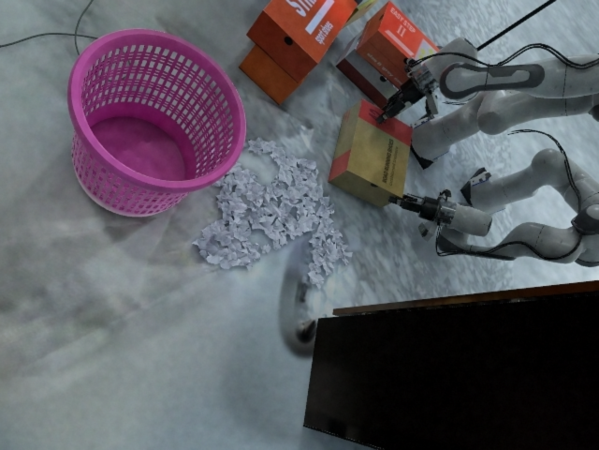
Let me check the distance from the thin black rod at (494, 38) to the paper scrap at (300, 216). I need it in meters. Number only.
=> 1.167
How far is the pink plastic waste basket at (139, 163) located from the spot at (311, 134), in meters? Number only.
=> 0.574
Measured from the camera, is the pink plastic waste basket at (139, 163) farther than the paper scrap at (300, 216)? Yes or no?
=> No.
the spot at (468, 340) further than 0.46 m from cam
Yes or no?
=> Yes.
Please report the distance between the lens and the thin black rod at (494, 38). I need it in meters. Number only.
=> 1.701
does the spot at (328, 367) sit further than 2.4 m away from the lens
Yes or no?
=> No.
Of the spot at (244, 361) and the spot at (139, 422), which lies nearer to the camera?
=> spot at (139, 422)
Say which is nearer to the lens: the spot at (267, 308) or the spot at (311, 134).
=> spot at (267, 308)
